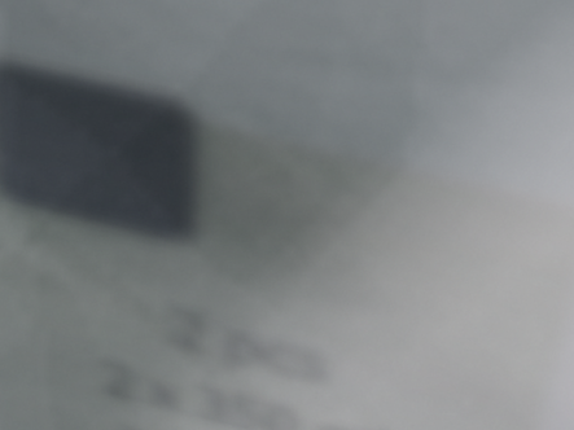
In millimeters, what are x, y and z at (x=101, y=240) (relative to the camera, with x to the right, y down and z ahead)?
(-19, 3, 147)

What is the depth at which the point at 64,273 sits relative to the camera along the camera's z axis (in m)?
0.153

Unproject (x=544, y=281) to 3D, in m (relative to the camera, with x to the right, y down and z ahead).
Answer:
(0.024, 0.006, 0.134)

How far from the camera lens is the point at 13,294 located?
157 mm

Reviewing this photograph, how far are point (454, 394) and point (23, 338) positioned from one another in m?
0.049

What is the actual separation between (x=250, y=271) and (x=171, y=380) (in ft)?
0.072

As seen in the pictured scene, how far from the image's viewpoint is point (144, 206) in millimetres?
142

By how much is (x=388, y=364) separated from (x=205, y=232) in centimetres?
2.4

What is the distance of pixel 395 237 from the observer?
13.6cm

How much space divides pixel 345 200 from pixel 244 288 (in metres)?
0.018

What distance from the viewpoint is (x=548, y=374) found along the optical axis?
0.143m

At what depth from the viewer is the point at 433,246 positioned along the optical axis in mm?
135

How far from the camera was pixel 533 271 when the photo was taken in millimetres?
134

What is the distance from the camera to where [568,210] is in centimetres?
12.8

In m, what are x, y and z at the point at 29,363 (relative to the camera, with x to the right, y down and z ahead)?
(-0.029, 0.017, 0.165)

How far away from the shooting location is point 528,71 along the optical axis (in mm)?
119
